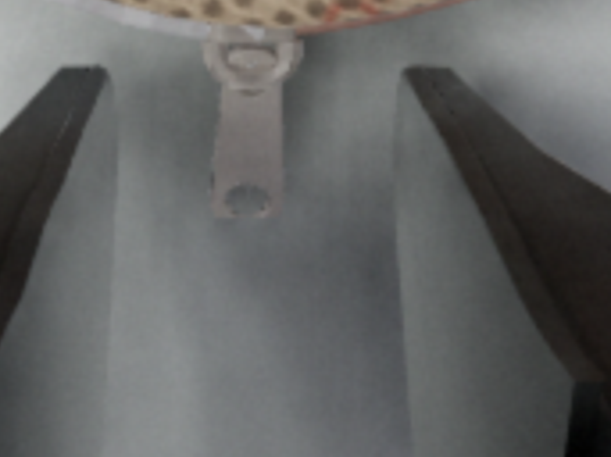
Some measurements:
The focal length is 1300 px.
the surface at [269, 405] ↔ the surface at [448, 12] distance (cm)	6
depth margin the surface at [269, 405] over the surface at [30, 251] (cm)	7
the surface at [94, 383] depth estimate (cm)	13
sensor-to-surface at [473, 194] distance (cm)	11
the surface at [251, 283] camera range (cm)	17
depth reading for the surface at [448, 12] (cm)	16
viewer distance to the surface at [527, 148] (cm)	12
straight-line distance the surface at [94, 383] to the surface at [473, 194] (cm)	4
